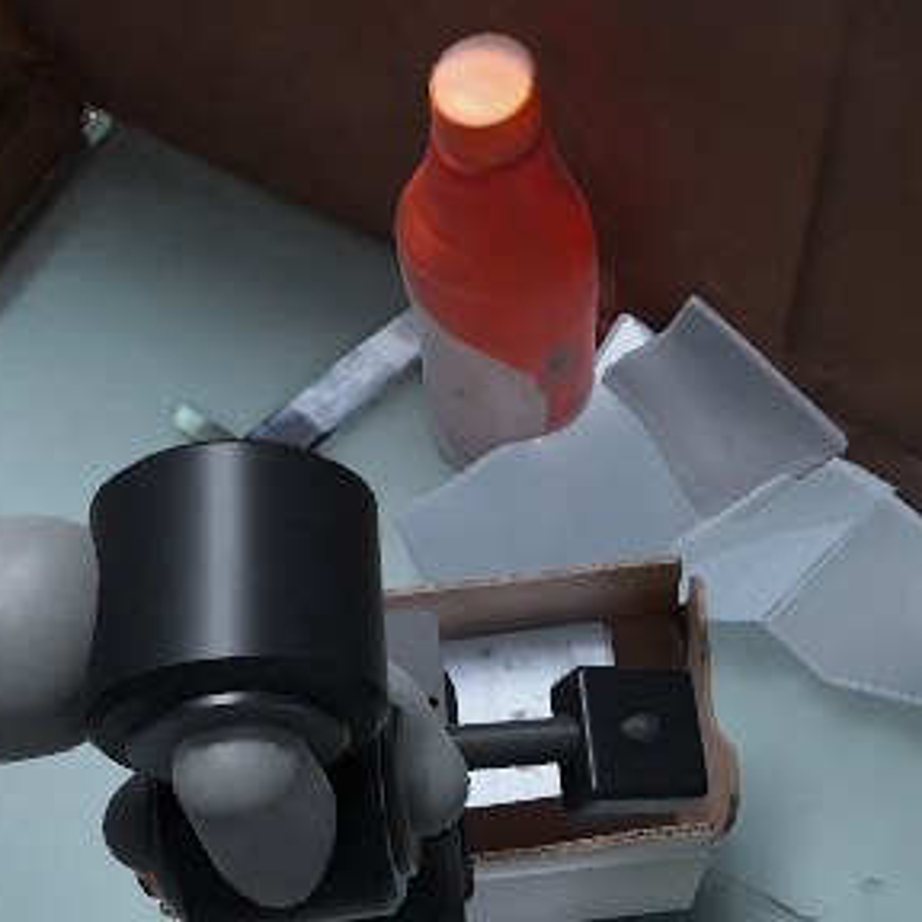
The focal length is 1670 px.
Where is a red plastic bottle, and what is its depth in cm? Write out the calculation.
Location: (497, 312)
Endpoints: (411, 304), (595, 267)
Span in pixels = sqrt((595 - 411)**2 + (304 - 267)**2) = 188 px
Physical span ~ 8.7 cm
Distance = focal length * physical span / span in pixels = 1670 * 8.7 / 188 = 77.3 cm
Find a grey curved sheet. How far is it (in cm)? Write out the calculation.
Location: (725, 420)
Endpoints: (654, 336), (774, 478)
Span in pixels = sqrt((774 - 654)**2 + (478 - 336)**2) = 186 px
Physical span ~ 9.2 cm
Distance = focal length * physical span / span in pixels = 1670 * 9.2 / 186 = 82.6 cm
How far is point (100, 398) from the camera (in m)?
0.90
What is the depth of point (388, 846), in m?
0.39
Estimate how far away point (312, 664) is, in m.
0.34
